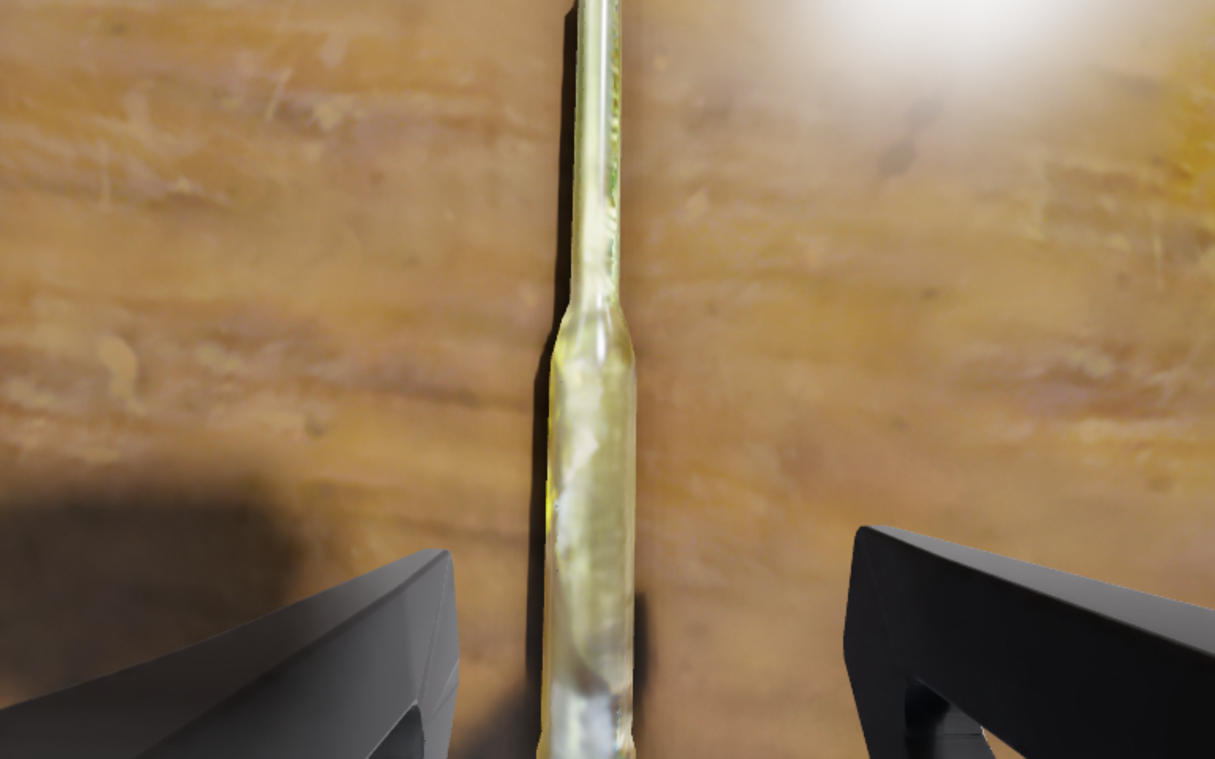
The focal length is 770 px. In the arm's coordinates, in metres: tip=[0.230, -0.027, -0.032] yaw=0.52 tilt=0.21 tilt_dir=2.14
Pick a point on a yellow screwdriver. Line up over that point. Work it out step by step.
Yellow screwdriver: pixel (598, 717)
Where the gripper would land: (637, 488)
Offset right in the image ≈ -0.005 m
Offset up in the image ≈ -0.029 m
Image right, in the arm's axes = (cos(yaw), sin(yaw)) = (cos(0.52), sin(0.52)) = (0.868, 0.497)
Image up, in the arm's axes = (-sin(yaw), cos(yaw)) = (-0.497, 0.868)
Move = offset right × image right + offset up × image up = -0.005 × (0.868, 0.497) + (-0.029) × (-0.497, 0.868) = (0.010, -0.028) m
New position = tip + move = (0.230, -0.027) + (0.010, -0.028) = (0.240, -0.055) m
Length of the move = √(0.010² + (-0.028)²) = 0.030 m
Lined up before the move (within 0.02 m)? 0.030 ≥ 0.02, so no
